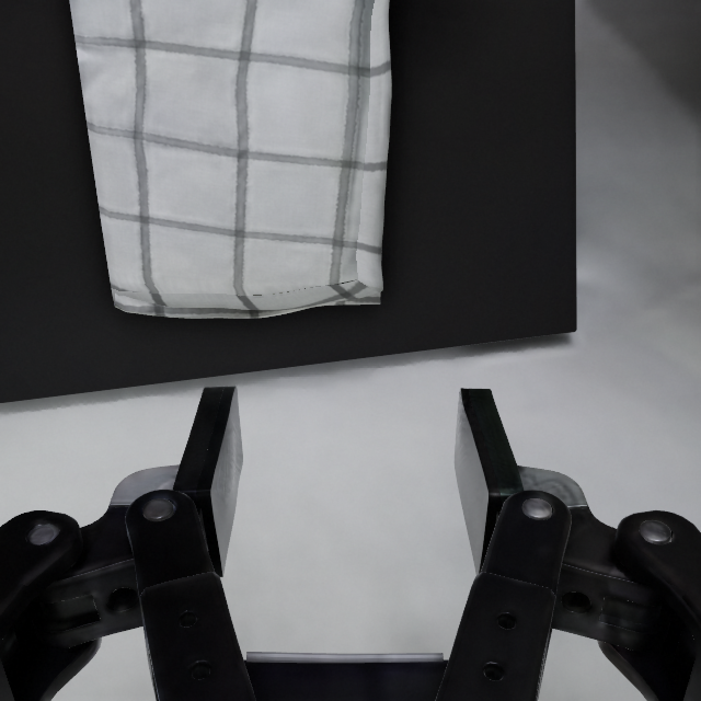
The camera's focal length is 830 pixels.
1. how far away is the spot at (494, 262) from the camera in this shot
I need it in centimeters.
Approx. 33.0 centimeters
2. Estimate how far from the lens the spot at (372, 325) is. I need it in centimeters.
Approx. 34.8 centimeters
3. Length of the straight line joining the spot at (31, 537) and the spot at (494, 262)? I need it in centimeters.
Approx. 23.2 centimeters
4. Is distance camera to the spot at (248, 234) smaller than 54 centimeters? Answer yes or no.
Yes
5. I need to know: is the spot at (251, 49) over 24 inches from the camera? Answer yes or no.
No
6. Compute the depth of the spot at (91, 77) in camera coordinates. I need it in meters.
Approx. 0.282 meters
